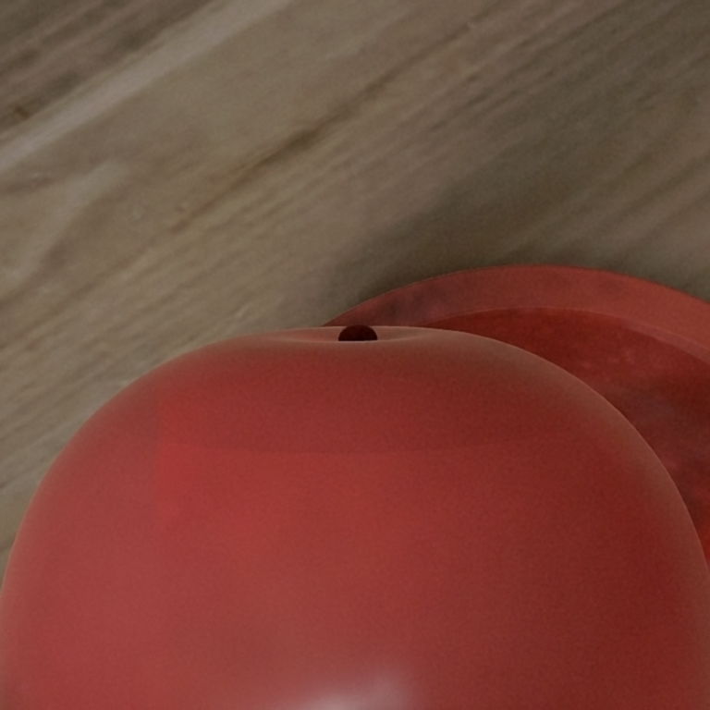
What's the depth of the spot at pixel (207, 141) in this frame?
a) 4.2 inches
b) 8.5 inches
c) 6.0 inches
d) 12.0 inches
b)

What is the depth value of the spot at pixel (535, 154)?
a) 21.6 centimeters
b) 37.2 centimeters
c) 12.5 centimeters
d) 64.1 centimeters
a)

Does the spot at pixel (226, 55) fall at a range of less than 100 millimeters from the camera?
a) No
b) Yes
a)

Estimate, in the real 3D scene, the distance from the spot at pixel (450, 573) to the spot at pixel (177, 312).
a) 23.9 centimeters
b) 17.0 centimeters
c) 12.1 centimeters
b)

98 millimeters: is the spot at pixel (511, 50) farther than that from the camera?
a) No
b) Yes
b)

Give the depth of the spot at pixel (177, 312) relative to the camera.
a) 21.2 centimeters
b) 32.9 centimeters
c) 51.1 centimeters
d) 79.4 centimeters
a)

